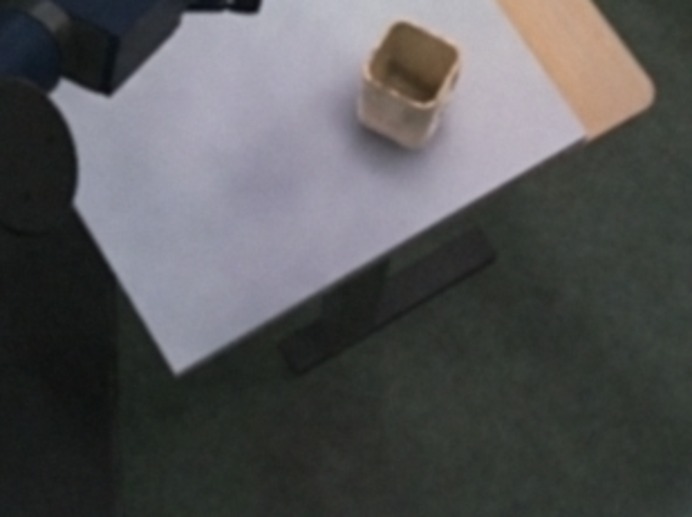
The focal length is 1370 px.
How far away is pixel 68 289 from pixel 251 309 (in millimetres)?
396

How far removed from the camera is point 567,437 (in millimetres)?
2023

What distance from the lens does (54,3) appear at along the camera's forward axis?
67.2cm

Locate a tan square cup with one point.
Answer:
(390, 74)

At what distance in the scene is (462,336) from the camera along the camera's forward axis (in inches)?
81.31

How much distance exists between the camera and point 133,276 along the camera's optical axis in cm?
135.9

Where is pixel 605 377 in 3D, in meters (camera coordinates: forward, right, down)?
(2.055, 0.392, 0.179)

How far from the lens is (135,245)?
136.9 cm

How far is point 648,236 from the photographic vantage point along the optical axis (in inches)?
83.94

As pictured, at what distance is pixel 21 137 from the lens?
0.529 m

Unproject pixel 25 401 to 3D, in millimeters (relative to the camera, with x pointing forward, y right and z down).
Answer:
(1624, -367, 164)

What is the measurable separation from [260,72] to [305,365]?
67.6cm

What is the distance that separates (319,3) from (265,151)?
0.182 metres

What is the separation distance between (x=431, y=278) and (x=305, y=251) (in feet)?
2.337

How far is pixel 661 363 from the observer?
2066 mm

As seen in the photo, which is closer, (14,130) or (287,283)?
(14,130)
